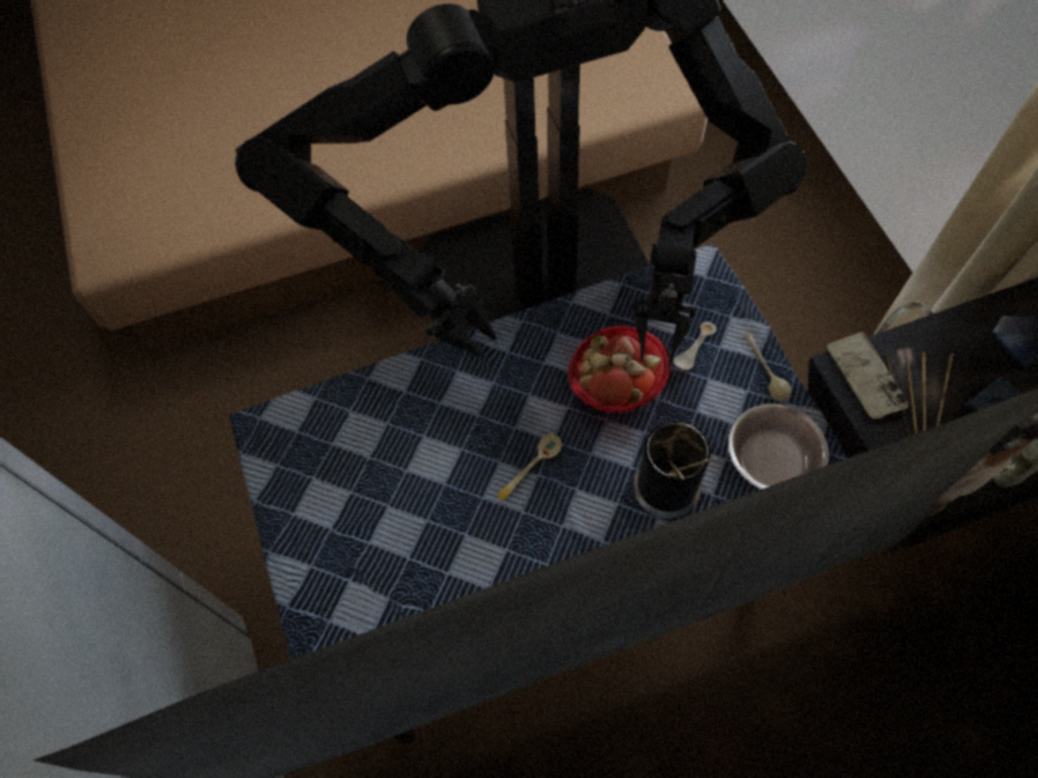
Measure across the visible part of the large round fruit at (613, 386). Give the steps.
True span ≈ 7.8 cm
Edge pixels: (589, 386), (632, 386)
Apparent span = 632 - 589 = 43 px
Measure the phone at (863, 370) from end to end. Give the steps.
True span ≈ 16.8 cm
Edge pixels: (843, 338), (891, 414)
Apparent span = √((891 - 843)² + (414 - 338)²) = 90 px
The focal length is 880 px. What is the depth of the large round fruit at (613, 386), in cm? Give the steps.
Distance from the camera = focal length · true span / apparent span = 880 · 7.8 / 43 = 159.6 cm
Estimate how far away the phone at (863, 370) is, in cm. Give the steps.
Distance from the camera = focal length · true span / apparent span = 880 · 16.8 / 90 = 164.3 cm
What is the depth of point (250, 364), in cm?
261.9
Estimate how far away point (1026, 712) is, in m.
2.098
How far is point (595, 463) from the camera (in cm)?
162.4
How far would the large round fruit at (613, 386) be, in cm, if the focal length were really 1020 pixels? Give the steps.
Distance from the camera = focal length · true span / apparent span = 1020 · 7.8 / 43 = 185.0 cm
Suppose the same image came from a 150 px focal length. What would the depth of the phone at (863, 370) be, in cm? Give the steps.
Distance from the camera = focal length · true span / apparent span = 150 · 16.8 / 90 = 28.0 cm
